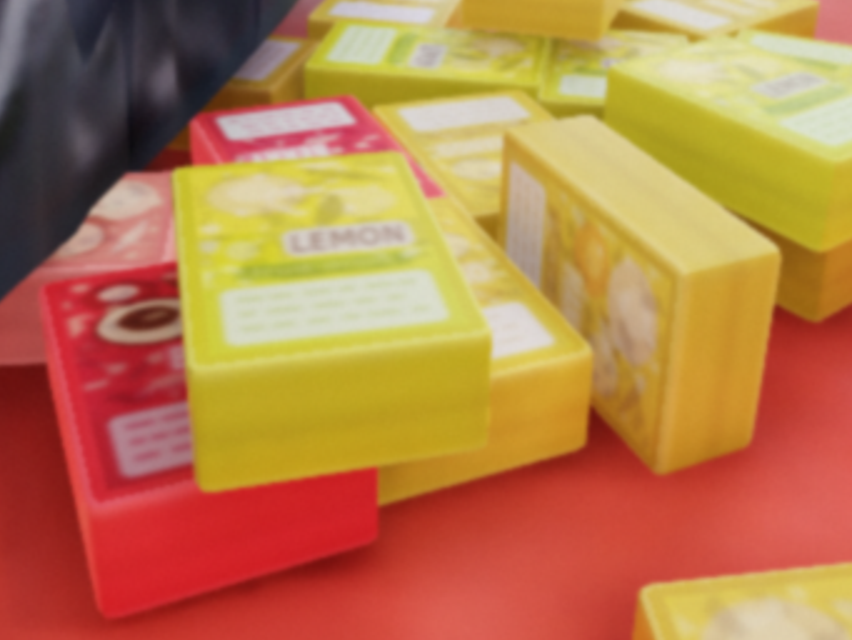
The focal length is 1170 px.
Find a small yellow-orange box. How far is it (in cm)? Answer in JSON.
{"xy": [658, 323], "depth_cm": 7.6}
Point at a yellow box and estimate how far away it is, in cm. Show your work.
Pixel: (401, 341)
Edge pixels: (182, 330), (479, 306)
Size in the image = √((479 − 182)² + (330 − 306)²) = 298 px
Real size ≈ 1.6 cm
Depth = focal length × real size ÷ size in the image = 1170 × 1.6 ÷ 298 = 6.3 cm
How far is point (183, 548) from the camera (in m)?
0.065
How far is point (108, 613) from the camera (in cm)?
6.5
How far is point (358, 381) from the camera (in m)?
0.063
